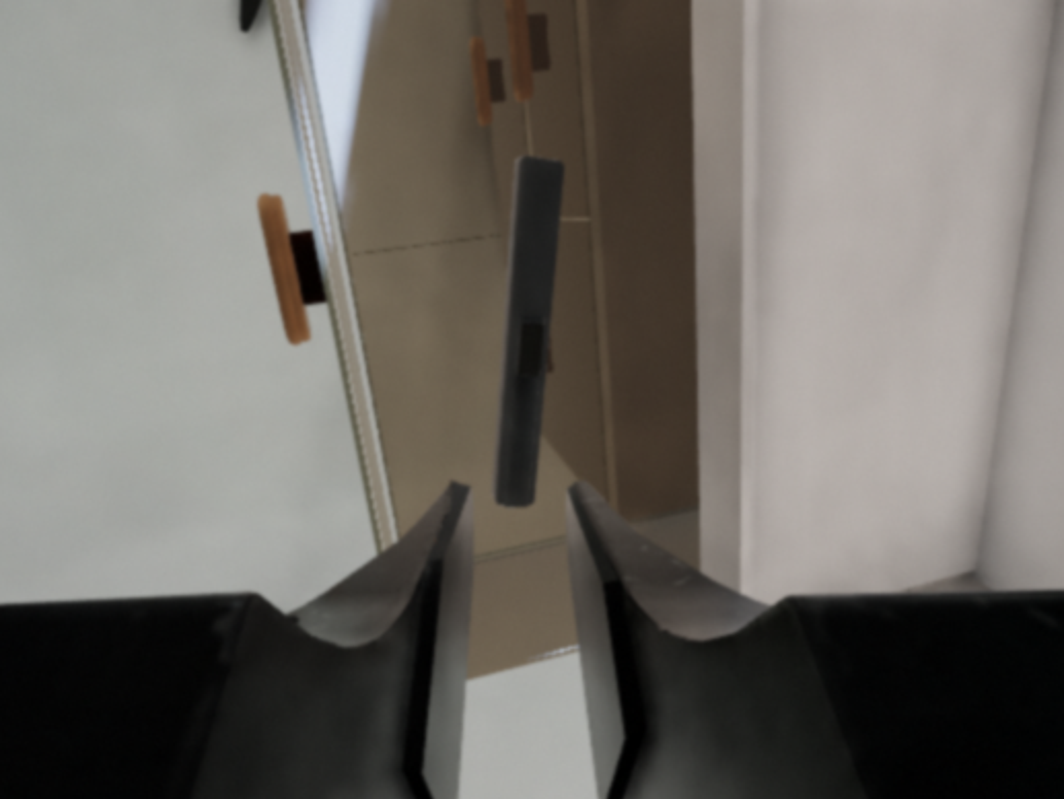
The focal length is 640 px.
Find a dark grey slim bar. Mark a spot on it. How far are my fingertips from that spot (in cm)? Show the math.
Where the fingertips would meet: at (515, 479), depth ≈ 14.3 cm
Dark grey slim bar: at (538, 289), depth ≈ 18.6 cm
Ahead = object depth - fingertip depth = 18.6 - 14.3 = 4.3 cm
Right of the fingertips ≈ 0.6 cm
Down from the fingertips ≈ -5.1 cm
Total distance = √(ahead² + right² + down²) = √(4.3² + 0.6² + (-5.1)²) = 6.7 cm
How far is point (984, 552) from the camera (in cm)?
18.5
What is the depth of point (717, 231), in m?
0.134
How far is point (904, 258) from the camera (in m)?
0.153
